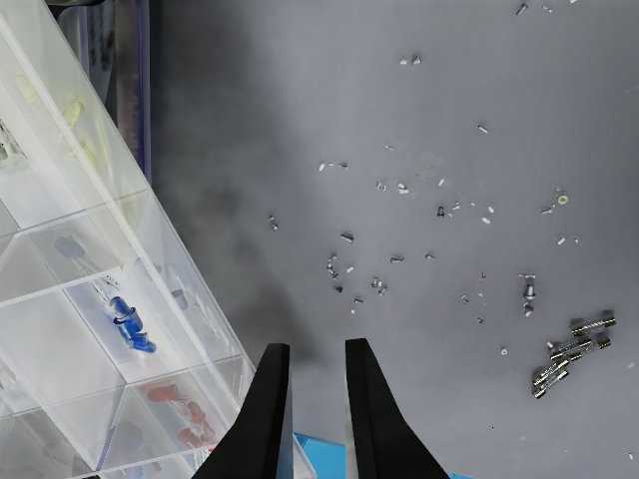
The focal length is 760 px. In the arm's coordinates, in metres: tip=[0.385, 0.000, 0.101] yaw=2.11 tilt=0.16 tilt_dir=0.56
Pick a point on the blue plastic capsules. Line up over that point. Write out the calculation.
Blue plastic capsules: at (127, 329)
Where the gripper would land: (319, 109)
Offset right in the picture ~ -0.061 m
Offset up in the picture ~ -0.038 m
Picture right, in the arm's axes = (cos(yaw), sin(yaw)) = (cos(2.11), sin(2.11)) = (-0.513, 0.858)
Picture up, in the arm's axes = (-sin(yaw), cos(yaw)) = (-0.858, -0.513)
Move = offset right * picture right + offset up * picture up = -0.061 * (-0.513, 0.858) + (-0.038) * (-0.858, -0.513) = (0.064, -0.033) m
Target = tip + move = (0.385, 0.000) + (0.064, -0.033) = (0.449, -0.033) m
Length of the move = sqrt(0.064**2 + (-0.033)**2) = 0.072 m
Lined up to begin with (within 0.02 m)? 0.072 >= 0.02, so no
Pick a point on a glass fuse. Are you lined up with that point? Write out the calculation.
Glass fuse: at (610, 320)
Where the gripper would land: (319, 109)
Offset right in the picture ~ 0.129 m
Offset up in the picture ~ -0.098 m
Picture right, in the arm's axes = (cos(yaw), sin(yaw)) = (cos(2.11), sin(2.11)) = (-0.513, 0.858)
Picture up, in the arm's axes = (-sin(yaw), cos(yaw)) = (-0.858, -0.513)
Move = offset right * picture right + offset up * picture up = 0.129 * (-0.513, 0.858) + (-0.098) * (-0.858, -0.513) = (0.018, 0.161) m
Target = tip + move = (0.385, 0.000) + (0.018, 0.161) = (0.403, 0.161) m
Length of the move = sqrt(0.018**2 + 0.161**2) = 0.162 m
Lined up (within 0.02 m)? 0.162 >= 0.02, so no
